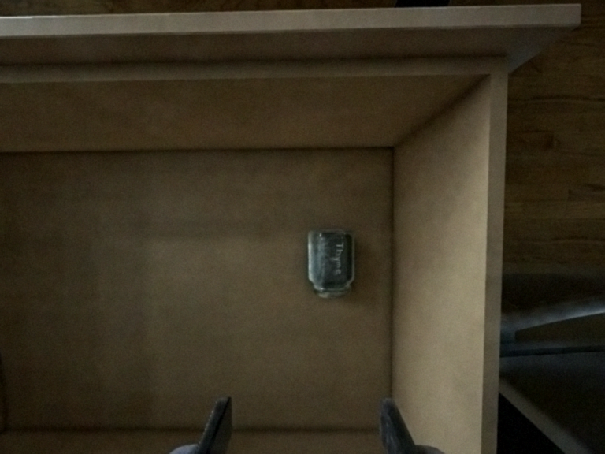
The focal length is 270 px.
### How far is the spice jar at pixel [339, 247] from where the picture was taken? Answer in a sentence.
The depth is 35.3 cm.

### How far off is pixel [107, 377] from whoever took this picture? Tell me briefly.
42.9 cm.

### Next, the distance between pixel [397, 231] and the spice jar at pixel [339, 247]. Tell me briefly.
Roughly 10.1 cm in a straight line.

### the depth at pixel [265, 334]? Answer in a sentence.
The depth is 42.2 cm.

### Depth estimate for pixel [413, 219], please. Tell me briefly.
33.2 cm or so.

